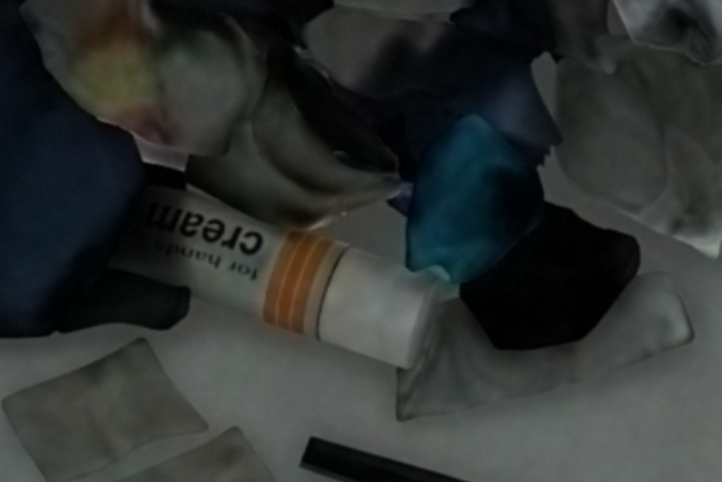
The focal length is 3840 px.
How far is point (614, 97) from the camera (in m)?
1.145
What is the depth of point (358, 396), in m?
1.144
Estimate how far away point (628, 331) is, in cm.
114.1
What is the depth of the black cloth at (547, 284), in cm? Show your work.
Real size ≈ 4.9 cm
Endpoints: (490, 341), (604, 229)
Apparent size = √((604 − 490)² + (341 − 229)²) = 160 px
Depth = focal length × real size ÷ apparent size = 3840 × 4.9 ÷ 160 = 117.6 cm
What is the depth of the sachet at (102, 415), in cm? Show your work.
Real size ≈ 4.8 cm
Endpoints: (25, 449), (173, 384)
Apparent size = √((173 − 25)² + (449 − 384)²) = 162 px
Depth = focal length × real size ÷ apparent size = 3840 × 4.8 ÷ 162 = 113.8 cm
